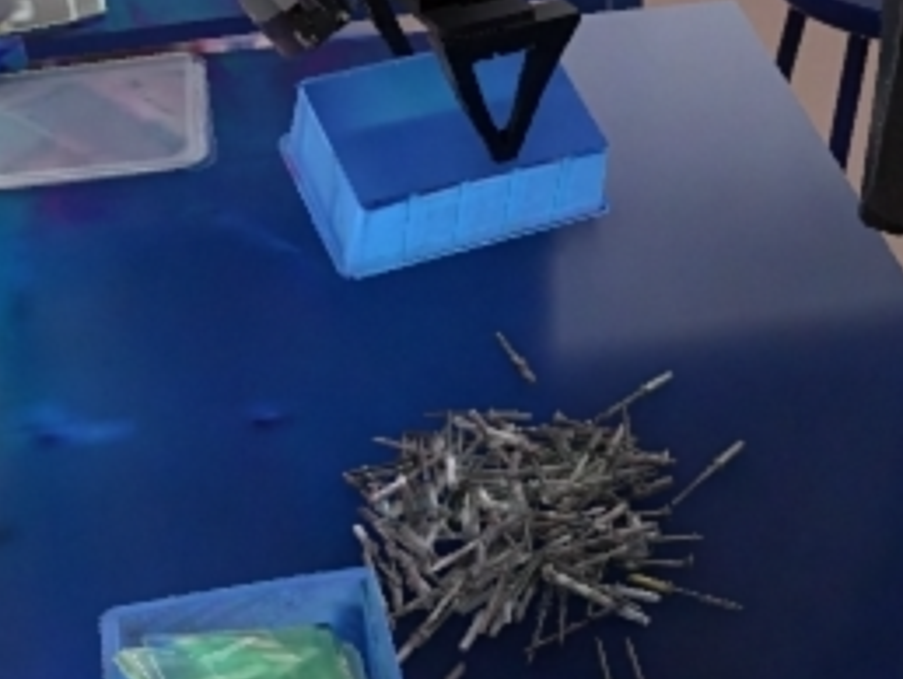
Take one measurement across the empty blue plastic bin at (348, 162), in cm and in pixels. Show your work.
Actual size ≈ 10.1 cm
Opposite edges: (419, 52), (471, 248)
Size in the image = sqrt((471 - 419)^2 + (248 - 52)^2) = 203 px
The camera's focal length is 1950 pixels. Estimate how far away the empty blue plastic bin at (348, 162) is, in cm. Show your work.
Distance from the camera = focal length * actual size / size in the image = 1950 * 10.1 / 203 = 97.0 cm
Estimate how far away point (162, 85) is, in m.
1.098
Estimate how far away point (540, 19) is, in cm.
88.4
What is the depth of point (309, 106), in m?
0.943
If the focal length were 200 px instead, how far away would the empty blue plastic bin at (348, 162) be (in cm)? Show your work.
Distance from the camera = focal length * actual size / size in the image = 200 * 10.1 / 203 = 10.0 cm
